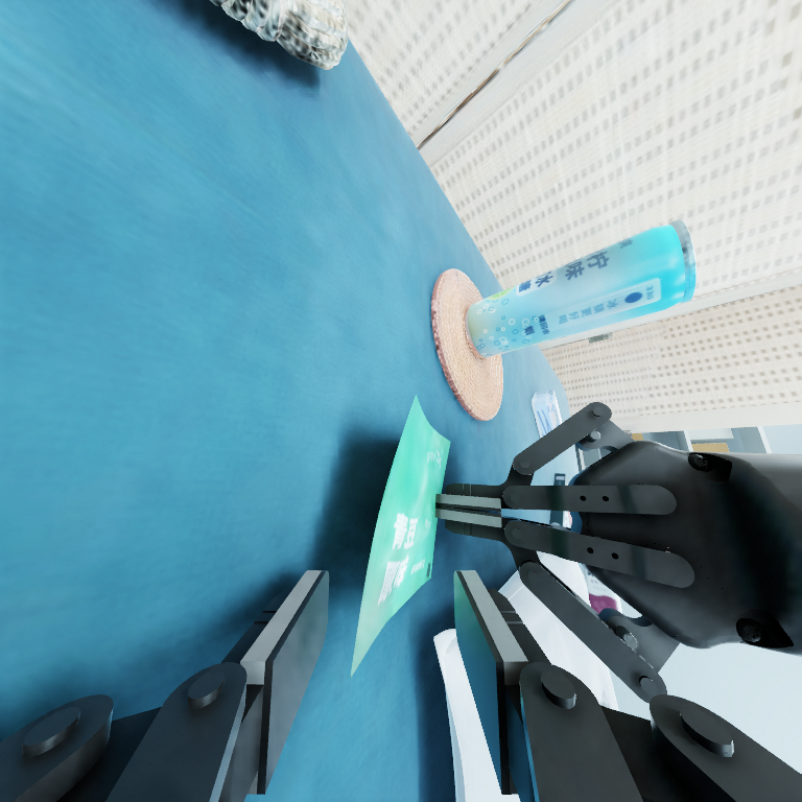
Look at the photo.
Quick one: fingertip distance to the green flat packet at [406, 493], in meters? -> About 0.038 meters straight-line.
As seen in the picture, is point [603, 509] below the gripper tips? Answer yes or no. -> No.
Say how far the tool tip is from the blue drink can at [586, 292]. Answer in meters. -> That's about 0.223 meters.
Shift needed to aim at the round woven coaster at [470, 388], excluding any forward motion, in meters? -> Go 0.067 meters to the right and 0.098 meters up.
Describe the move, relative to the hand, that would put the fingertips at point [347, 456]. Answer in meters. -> Move 0.023 meters to the left, 0.045 meters up and 0.036 meters forward.
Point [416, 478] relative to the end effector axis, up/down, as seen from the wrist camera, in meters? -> 0.036 meters up relative to the gripper axis.
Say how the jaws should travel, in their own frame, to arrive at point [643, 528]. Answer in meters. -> The TCP reaches point [643, 528] after a tool-frame translation of 0.114 meters to the right, 0.014 meters up and 0.032 meters forward.
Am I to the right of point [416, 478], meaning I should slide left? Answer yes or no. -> No
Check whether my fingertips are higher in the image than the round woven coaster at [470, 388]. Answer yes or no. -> No.
